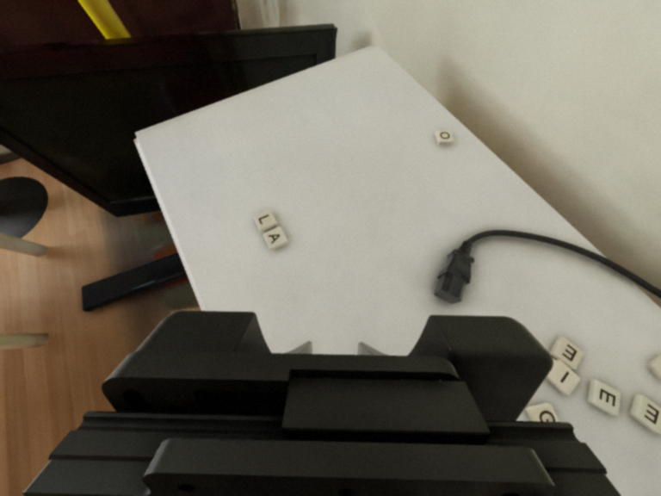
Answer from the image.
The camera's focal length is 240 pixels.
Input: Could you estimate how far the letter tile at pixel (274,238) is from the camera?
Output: 23.1 centimeters
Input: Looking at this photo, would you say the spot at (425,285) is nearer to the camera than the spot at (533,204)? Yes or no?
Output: yes
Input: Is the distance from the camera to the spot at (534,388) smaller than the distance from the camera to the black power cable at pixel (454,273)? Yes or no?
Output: yes
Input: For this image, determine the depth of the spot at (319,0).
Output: 59.7 centimeters
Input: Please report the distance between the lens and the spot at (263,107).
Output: 30.4 centimeters
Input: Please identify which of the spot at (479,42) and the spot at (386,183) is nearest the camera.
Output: the spot at (386,183)
